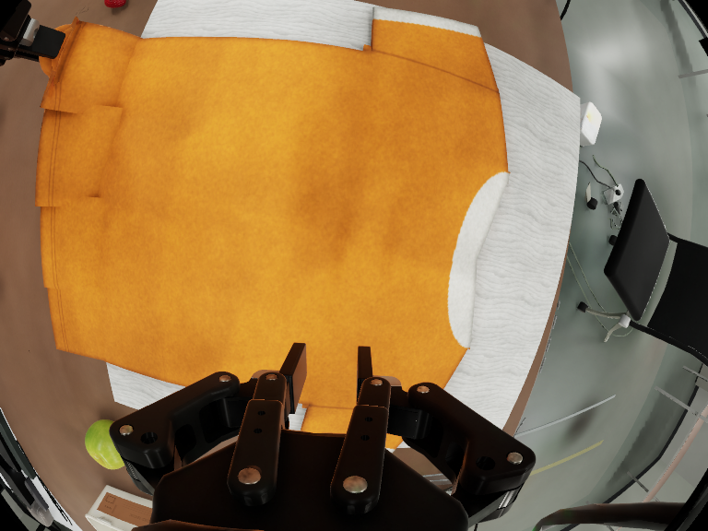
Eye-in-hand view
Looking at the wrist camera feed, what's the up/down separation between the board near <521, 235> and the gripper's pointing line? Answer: up 6.8 cm
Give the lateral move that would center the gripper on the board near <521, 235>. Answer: right 16.6 cm
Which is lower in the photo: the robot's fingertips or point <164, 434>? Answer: point <164, 434>
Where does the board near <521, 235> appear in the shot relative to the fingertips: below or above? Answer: above
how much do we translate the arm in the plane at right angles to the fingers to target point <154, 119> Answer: left 14.3 cm, up 16.4 cm
